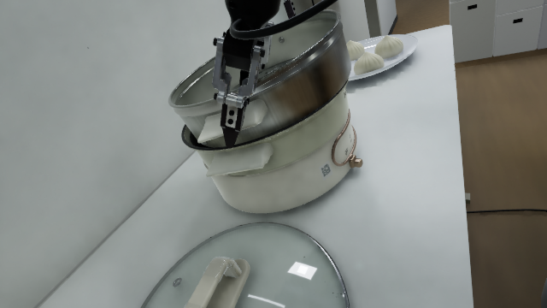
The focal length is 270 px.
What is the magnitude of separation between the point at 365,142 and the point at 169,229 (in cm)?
39.6

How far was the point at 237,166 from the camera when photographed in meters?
0.342

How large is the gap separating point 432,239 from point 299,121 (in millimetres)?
206

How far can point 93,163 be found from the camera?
53.3 cm

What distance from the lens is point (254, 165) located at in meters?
0.331

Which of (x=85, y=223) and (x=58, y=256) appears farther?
(x=85, y=223)

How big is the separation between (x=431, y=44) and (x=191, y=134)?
0.706 metres

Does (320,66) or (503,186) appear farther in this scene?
(503,186)

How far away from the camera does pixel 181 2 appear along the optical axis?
2.344ft

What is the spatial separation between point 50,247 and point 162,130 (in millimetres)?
314

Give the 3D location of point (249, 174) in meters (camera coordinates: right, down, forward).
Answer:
(-0.034, 0.030, 0.393)

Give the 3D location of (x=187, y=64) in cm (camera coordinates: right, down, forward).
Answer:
(-23.1, -24.0, 72.8)

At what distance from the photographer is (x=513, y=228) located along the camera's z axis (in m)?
1.001

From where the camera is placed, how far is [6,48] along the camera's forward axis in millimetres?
430

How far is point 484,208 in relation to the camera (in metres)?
1.104

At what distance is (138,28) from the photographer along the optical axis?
0.613 metres

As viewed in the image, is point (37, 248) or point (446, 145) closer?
point (446, 145)
